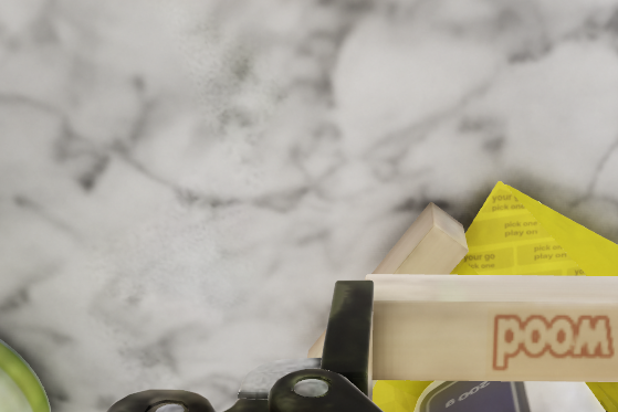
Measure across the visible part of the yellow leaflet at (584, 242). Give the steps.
True span ≈ 1.3 cm
Edge pixels: (574, 262), (591, 230)
Apparent span = √((591 − 574)² + (262 − 230)²) = 36 px
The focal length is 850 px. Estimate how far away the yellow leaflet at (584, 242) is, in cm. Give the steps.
Distance = focal length × true span ÷ apparent span = 850 × 1.3 ÷ 36 = 30.7 cm
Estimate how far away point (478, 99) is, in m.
0.28
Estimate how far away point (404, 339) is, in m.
0.15
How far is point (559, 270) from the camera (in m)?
0.30
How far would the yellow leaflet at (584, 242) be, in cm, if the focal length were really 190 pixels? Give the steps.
Distance = focal length × true span ÷ apparent span = 190 × 1.3 ÷ 36 = 6.9 cm
